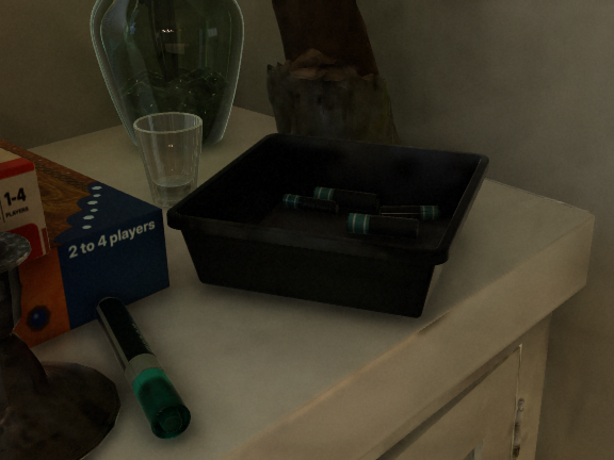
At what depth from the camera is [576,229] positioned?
0.58 metres

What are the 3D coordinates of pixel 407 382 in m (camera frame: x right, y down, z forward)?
(0.058, 0.089, 0.464)

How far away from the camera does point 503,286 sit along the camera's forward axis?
1.711 feet

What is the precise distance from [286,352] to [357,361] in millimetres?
40

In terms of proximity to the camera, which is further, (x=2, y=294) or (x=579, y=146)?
(x=579, y=146)

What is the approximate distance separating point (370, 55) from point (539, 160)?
6.37 inches

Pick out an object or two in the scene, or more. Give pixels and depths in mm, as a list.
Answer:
- battery (387,223): 551 mm
- small glass (166,168): 603 mm
- green marker (133,346): 413 mm
- black tray (303,243): 453 mm

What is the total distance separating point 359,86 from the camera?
61.8 cm

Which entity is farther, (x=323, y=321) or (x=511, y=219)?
(x=511, y=219)

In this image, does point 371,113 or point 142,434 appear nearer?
point 142,434

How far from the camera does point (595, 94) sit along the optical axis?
0.57 m

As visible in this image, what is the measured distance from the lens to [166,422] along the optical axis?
0.37 meters

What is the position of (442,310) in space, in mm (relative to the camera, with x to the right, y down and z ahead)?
(81, 48, 477)

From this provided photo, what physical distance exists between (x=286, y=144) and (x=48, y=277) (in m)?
0.23

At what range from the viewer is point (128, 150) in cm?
74.7

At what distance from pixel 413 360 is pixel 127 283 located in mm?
174

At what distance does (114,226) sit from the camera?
1.520 feet

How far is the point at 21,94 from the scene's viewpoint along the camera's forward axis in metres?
0.73
